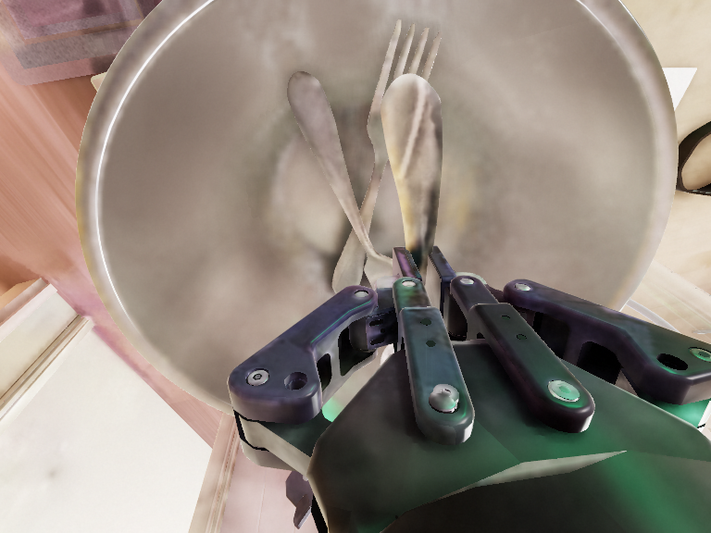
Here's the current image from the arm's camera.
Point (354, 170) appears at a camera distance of 10.2 in.
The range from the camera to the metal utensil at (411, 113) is 5.2 in.
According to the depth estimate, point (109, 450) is 56.7 in from the camera.
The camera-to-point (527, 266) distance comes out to 9.1 in.
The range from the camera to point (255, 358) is 3.5 in.
